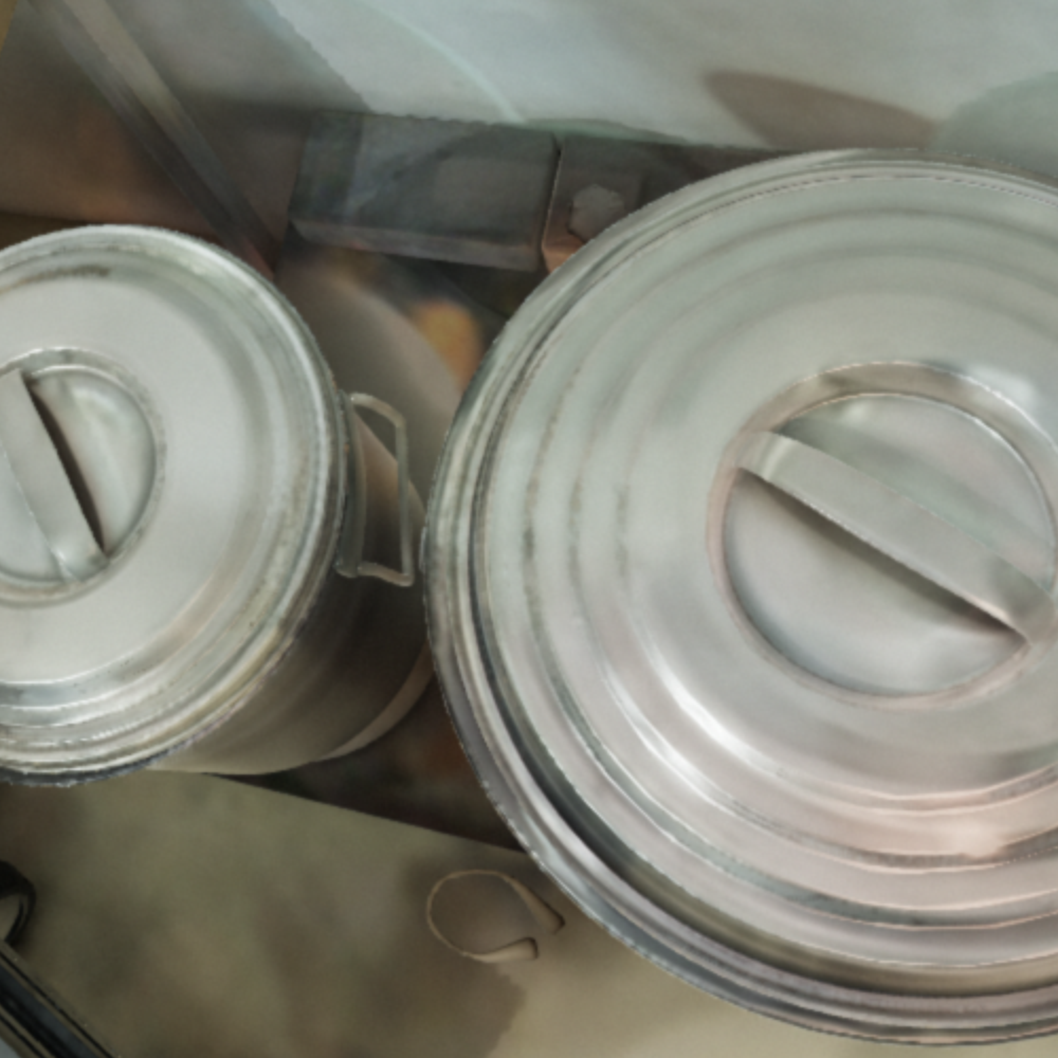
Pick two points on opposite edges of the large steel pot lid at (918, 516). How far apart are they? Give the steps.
Actual span ≈ 36.4 cm
Endpoints: (918, 161), (918, 1025)
Span in the image = 1025 - 161 = 864 px
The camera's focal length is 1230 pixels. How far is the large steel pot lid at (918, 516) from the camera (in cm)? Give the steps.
Distance = focal length * actual span / span in the image = 1230 * 36.4 / 864 = 51.8 cm
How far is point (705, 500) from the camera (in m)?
0.521
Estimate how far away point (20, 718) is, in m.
0.625
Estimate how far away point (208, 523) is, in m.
0.618
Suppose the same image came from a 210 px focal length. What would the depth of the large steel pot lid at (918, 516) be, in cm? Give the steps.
Distance = focal length * actual span / span in the image = 210 * 36.4 / 864 = 8.8 cm
